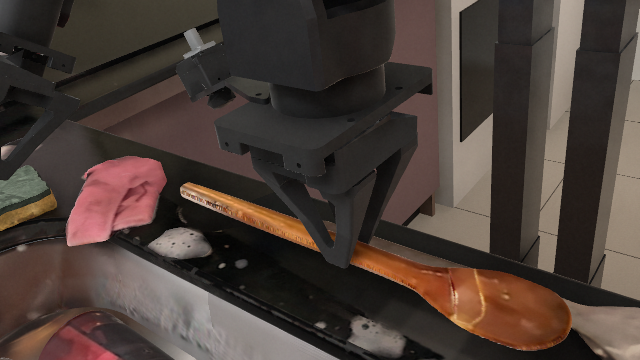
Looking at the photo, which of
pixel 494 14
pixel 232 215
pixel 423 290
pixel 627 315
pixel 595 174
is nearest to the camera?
pixel 423 290

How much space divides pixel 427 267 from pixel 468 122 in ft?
5.51

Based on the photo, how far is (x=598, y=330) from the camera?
31.1cm

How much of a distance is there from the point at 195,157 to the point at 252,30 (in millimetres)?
816

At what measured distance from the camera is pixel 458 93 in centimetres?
180.7

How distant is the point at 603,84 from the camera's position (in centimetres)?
62.4

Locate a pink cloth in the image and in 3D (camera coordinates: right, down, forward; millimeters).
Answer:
(109, 197), at (-194, 16, 519)

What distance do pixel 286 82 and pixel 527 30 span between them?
50.0cm

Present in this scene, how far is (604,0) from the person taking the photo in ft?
1.92

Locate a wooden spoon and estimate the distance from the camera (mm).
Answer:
(460, 297), 283 mm

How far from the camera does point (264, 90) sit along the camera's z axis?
28.7cm

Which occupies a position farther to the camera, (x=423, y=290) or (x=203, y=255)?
(x=203, y=255)

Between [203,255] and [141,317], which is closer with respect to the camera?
[203,255]

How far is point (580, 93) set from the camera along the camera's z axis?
0.65 m

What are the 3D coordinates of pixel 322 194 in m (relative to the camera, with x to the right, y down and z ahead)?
(0.001, 0.007, 0.273)

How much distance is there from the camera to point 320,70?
0.23 meters

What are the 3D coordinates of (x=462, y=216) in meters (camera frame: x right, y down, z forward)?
(0.492, 0.126, 1.946)

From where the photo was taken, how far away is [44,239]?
0.52m

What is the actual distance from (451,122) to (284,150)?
1654 millimetres
